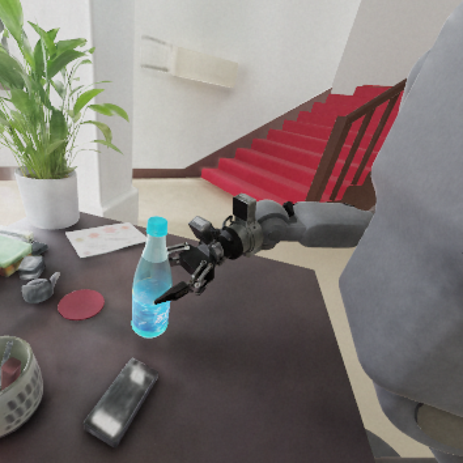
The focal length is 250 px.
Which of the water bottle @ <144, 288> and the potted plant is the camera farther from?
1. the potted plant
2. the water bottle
1
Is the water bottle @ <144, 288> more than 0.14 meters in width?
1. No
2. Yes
1
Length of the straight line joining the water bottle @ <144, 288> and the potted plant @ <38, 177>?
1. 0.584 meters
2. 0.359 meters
1
